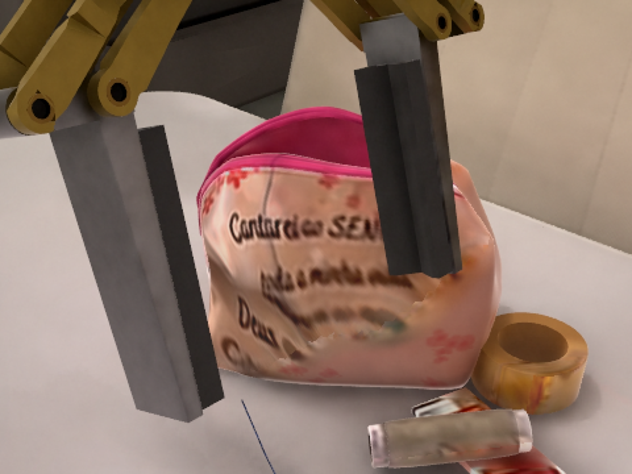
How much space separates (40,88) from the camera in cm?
17.5

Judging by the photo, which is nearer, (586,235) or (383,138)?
(383,138)

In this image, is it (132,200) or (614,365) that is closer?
(132,200)

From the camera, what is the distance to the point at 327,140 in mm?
403

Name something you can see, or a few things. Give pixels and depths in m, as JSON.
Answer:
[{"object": "beige thread spool", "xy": [502, 436], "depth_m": 0.322}, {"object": "yellowish roll", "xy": [527, 354], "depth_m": 0.388}]

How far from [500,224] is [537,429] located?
0.17 metres

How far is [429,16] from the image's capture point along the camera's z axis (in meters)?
0.26

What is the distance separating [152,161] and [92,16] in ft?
0.11

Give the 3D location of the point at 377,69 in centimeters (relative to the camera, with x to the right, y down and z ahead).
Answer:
(1.9, -5.1, 27.6)

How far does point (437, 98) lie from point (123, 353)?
0.406ft

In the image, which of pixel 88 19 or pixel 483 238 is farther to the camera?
pixel 483 238

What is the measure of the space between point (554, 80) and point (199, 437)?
0.33 m

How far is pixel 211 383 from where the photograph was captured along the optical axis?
0.706 ft

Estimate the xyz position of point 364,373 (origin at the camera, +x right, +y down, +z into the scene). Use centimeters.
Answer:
(1.9, 5.4, 36.0)

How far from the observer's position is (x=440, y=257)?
11.03 inches

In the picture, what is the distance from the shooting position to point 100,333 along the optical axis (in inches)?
15.63

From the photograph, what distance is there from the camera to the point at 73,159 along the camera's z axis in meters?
0.20

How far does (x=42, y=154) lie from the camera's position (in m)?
0.55
